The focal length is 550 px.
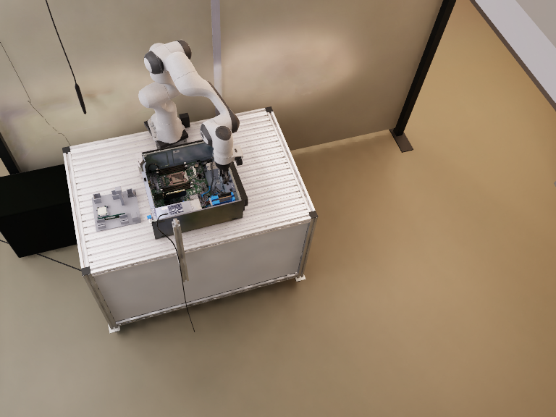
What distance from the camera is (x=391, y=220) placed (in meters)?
3.860

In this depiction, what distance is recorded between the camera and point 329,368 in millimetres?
3263

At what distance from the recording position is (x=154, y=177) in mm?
2898

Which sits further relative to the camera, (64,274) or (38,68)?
(64,274)

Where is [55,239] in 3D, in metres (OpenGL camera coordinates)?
(-1.395, -0.193, -3.434)

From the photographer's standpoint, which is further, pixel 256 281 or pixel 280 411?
pixel 256 281

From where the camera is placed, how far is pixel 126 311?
311.0 cm

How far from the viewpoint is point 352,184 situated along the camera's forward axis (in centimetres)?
400.5

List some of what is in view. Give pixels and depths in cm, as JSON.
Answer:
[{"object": "grey parts holder plate", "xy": [116, 201], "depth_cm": 282.0}]

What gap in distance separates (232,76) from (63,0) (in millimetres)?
1039

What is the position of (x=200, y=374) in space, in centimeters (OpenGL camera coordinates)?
(-45.3, -96.8, -319.2)

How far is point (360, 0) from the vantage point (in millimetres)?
3072

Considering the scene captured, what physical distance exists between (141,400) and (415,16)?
2.767m

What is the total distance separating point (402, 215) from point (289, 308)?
1087 millimetres

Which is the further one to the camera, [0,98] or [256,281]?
[256,281]

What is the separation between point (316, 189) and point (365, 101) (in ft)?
2.331

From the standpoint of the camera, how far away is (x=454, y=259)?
3.725 meters

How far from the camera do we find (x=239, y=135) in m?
3.119
